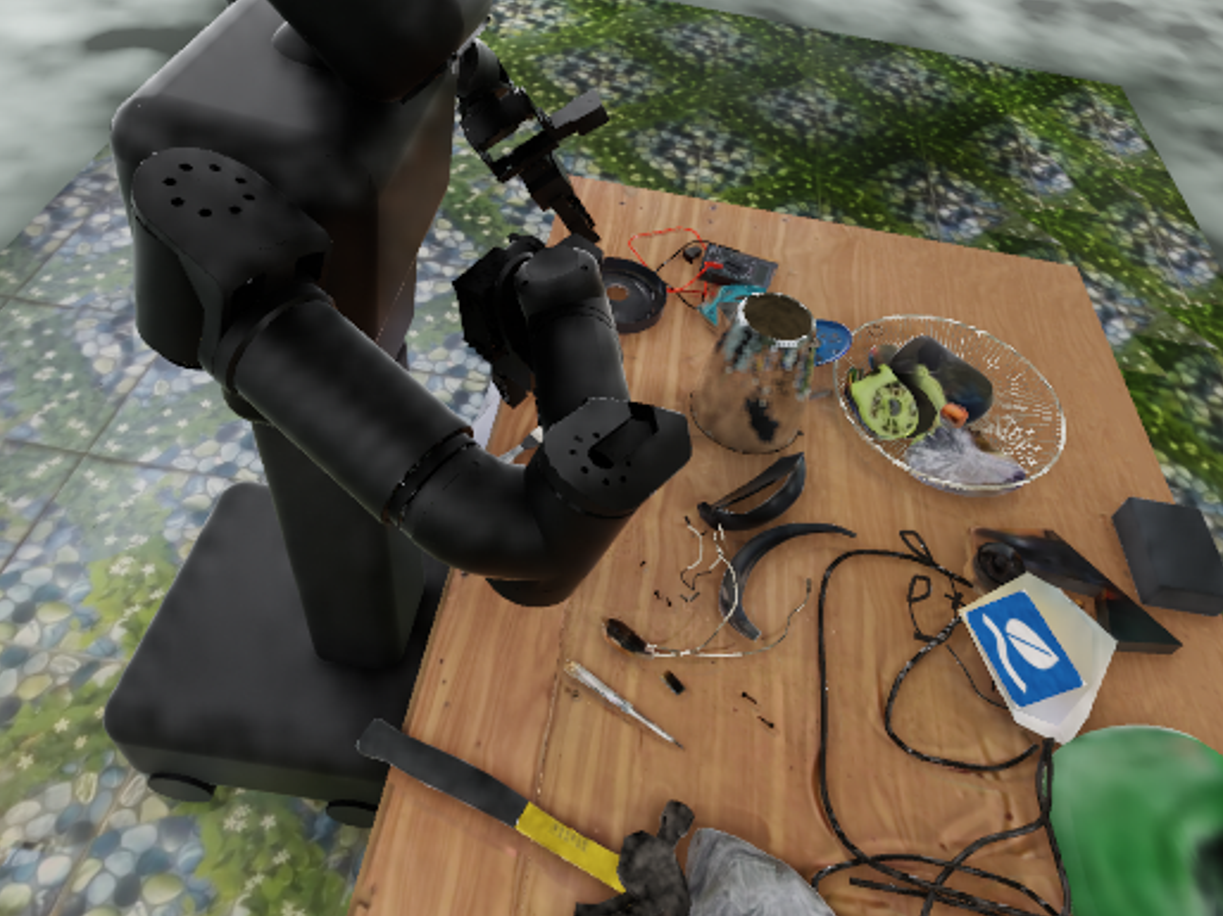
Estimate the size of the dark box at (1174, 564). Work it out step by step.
Real size ≈ 14.9 cm
Edges: (1147, 499), (1195, 613)
Size in the image = √((1195 − 1147)² + (613 − 499)²) = 124 px
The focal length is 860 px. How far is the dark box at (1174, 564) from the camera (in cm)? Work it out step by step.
Depth = focal length × real size ÷ size in the image = 860 × 14.9 ÷ 124 = 103.3 cm
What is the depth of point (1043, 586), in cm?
95.7
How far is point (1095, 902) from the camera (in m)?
0.796
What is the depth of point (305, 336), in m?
0.555
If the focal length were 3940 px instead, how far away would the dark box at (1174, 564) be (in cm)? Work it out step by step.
Depth = focal length × real size ÷ size in the image = 3940 × 14.9 ÷ 124 = 473.4 cm
